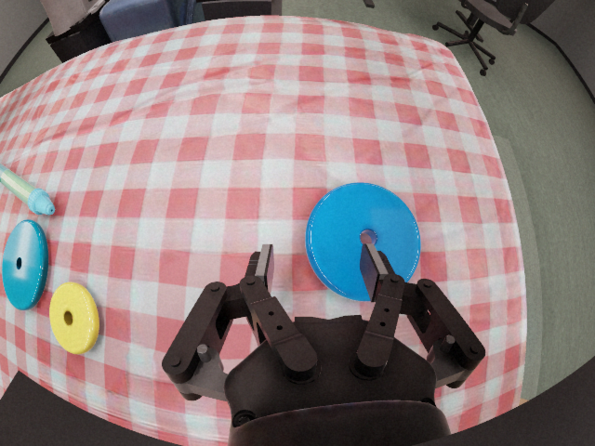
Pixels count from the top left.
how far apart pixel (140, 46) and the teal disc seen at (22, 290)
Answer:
40.0 centimeters
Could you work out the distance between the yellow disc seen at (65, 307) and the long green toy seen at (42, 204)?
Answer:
12.4 centimeters
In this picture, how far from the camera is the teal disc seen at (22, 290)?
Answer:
17.1 centimeters
